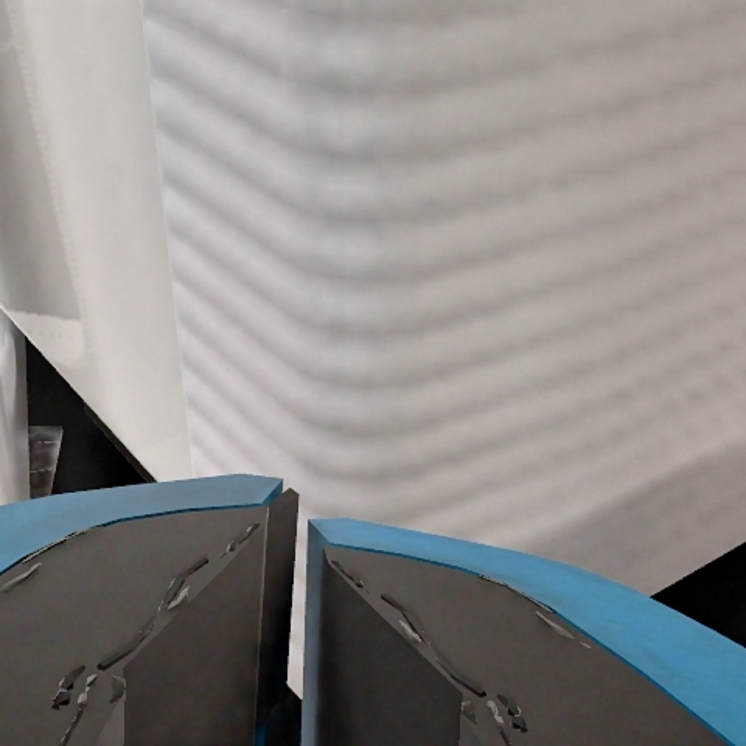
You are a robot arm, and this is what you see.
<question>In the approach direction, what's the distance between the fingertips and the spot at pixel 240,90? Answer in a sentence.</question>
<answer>For the fingertips to be even with the spot at pixel 240,90, the arm must advance 1.5 inches.</answer>
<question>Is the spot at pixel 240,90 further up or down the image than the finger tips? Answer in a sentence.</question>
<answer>In the image, the spot at pixel 240,90 appears further up.</answer>
